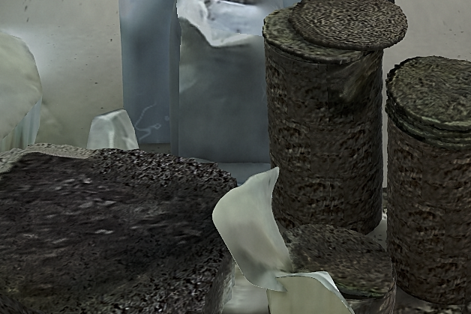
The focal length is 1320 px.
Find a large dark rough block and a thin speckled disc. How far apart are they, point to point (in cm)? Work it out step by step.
Large dark rough block: pixel (85, 234), depth ≈ 221.1 cm
Thin speckled disc: pixel (327, 18), depth ≈ 232.9 cm
Offset across the image ≈ 55.1 cm
Depth offset = 232.9 - 221.1 = 11.8 cm
Distance = sqrt(offset across the image^2 + depth offset^2) = sqrt(55.1^2 + 11.8^2) = 56.3 cm
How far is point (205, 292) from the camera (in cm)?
209.7
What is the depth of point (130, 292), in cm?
208.6
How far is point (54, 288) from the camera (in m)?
2.085
